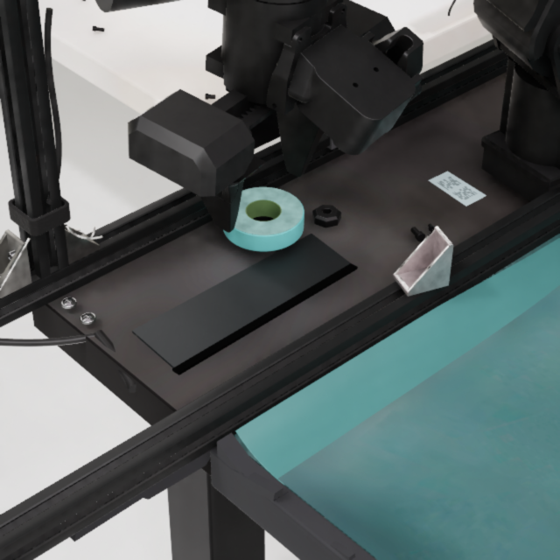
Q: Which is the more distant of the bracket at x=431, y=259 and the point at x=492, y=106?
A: point at x=492, y=106
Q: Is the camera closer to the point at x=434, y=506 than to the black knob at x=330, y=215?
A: yep
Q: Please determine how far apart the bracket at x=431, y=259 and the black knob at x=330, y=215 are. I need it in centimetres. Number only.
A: 9.6
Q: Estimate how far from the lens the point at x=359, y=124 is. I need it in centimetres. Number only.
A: 72.1
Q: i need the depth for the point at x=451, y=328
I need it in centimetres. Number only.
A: 77.9
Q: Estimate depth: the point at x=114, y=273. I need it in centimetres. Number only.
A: 82.5
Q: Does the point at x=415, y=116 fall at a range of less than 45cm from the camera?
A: nope
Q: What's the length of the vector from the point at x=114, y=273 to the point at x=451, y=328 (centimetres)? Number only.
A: 20.7
